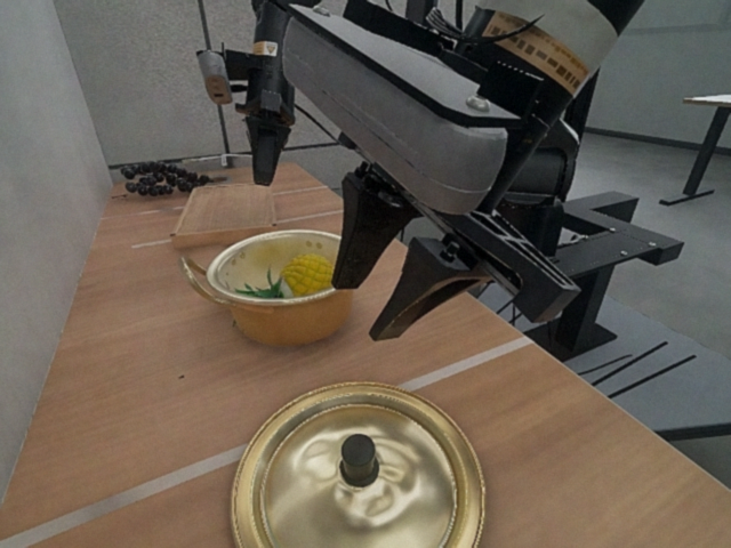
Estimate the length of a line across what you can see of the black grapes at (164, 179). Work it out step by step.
Real span ≈ 6.6 cm
Edges: (163, 162), (166, 193)
Span in pixels = √((166 − 163)² + (193 − 162)²) = 31 px
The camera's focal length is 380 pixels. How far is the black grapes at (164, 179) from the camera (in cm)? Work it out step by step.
Distance from the camera = focal length × real span ÷ span in pixels = 380 × 6.6 ÷ 31 = 80.9 cm
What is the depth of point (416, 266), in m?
0.180
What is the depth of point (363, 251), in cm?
23.7
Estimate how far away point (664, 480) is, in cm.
26.6
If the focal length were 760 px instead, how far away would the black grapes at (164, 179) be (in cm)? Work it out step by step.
Distance from the camera = focal length × real span ÷ span in pixels = 760 × 6.6 ÷ 31 = 161.8 cm
